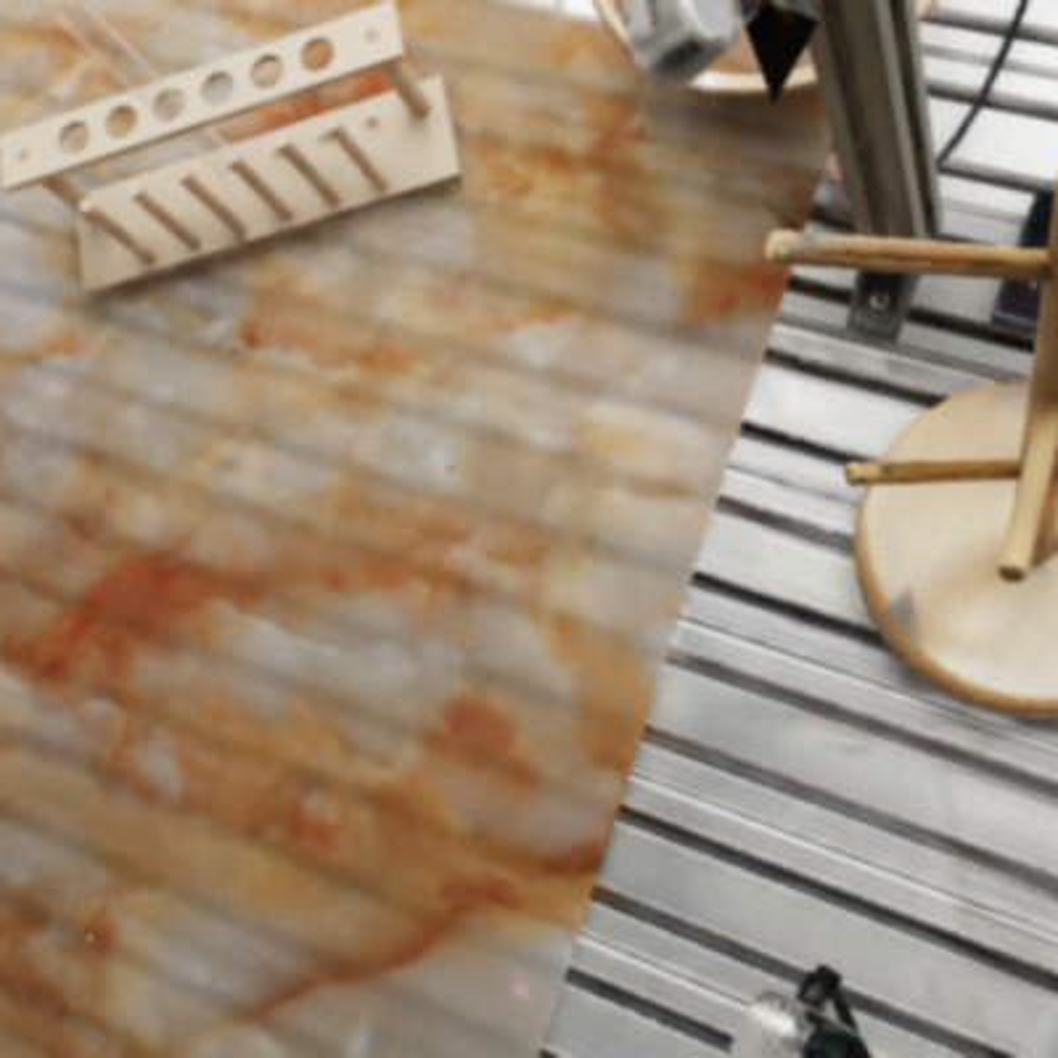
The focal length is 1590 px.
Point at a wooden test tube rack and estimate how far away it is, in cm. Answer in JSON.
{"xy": [173, 207], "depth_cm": 92.4}
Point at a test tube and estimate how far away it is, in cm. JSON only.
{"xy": [149, 80], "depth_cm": 81.3}
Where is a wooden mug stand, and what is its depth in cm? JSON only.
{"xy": [1027, 583], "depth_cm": 72.4}
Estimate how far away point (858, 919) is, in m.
0.726
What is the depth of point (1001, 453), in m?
0.742
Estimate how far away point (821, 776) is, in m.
0.747
